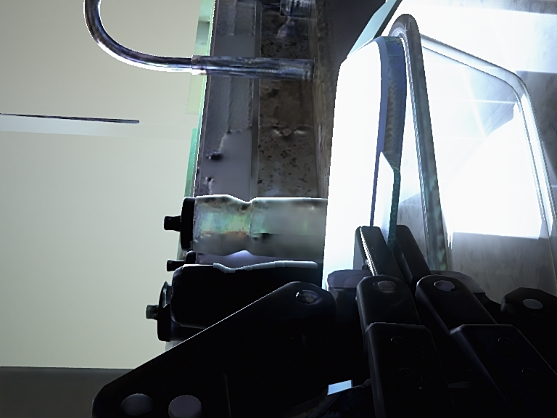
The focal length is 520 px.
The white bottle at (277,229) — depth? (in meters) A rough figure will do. Around 0.67 m
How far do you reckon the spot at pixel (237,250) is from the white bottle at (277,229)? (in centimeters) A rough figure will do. Around 6 cm
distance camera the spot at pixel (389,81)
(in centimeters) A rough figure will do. Around 17 cm
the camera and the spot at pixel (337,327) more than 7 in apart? No
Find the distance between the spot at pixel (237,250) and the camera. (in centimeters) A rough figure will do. Around 69 cm
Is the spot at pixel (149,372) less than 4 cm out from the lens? No
